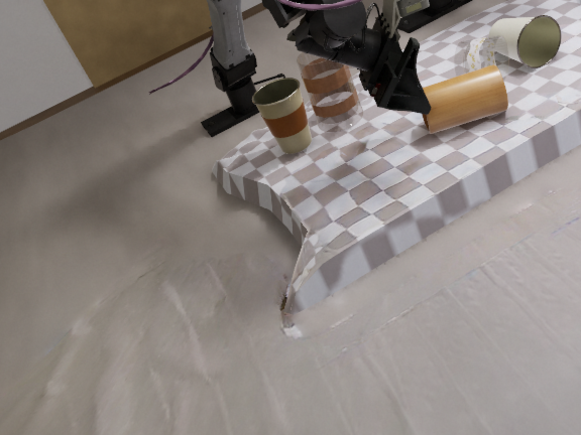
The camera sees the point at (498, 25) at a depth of 105.1 cm.
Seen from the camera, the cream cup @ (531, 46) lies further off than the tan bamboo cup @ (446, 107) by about 14.1 cm.
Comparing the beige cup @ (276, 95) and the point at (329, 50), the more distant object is the beige cup @ (276, 95).
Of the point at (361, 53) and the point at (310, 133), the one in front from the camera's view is the point at (361, 53).
